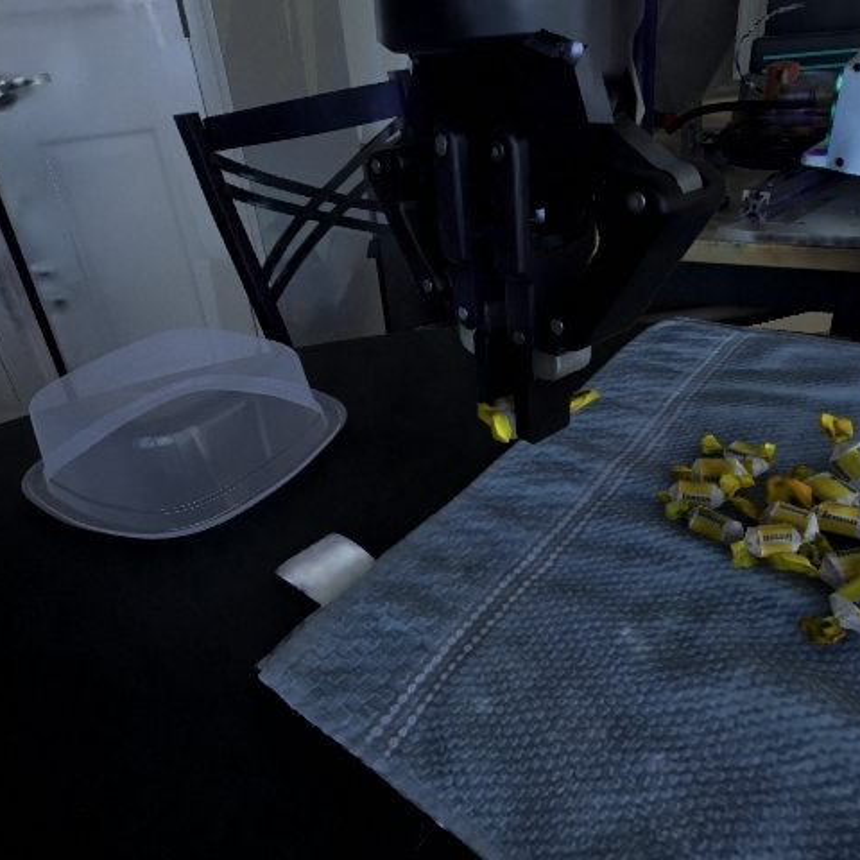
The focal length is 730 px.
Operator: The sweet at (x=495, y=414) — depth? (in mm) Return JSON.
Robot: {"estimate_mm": 248}
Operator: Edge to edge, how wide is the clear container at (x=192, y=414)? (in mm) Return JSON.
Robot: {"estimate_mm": 181}
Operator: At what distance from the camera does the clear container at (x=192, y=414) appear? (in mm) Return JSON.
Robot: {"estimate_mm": 386}
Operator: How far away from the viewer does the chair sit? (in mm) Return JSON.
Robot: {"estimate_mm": 1206}
